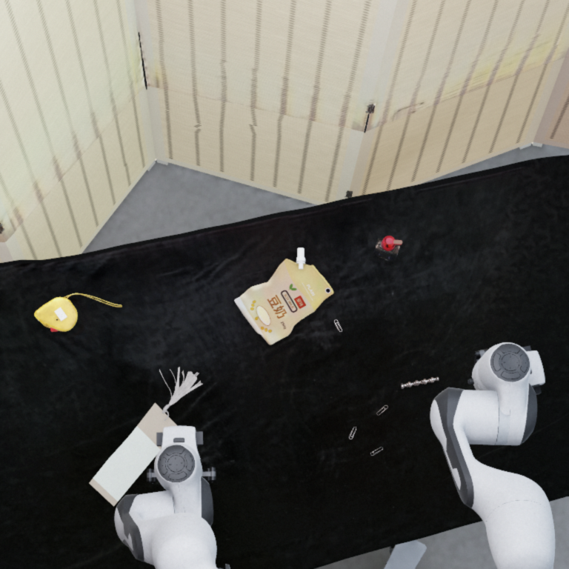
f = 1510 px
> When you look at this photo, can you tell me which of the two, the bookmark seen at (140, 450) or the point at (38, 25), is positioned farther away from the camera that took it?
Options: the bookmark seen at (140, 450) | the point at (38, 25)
the bookmark seen at (140, 450)
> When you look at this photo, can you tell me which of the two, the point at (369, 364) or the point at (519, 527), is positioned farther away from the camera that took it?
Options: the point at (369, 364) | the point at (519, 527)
the point at (369, 364)
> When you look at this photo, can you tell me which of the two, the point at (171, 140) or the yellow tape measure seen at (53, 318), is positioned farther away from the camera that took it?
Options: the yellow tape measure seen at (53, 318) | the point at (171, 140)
the point at (171, 140)
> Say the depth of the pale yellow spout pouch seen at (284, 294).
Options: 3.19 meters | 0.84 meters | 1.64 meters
3.19 meters
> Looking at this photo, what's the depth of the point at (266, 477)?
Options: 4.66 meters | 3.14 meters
3.14 meters
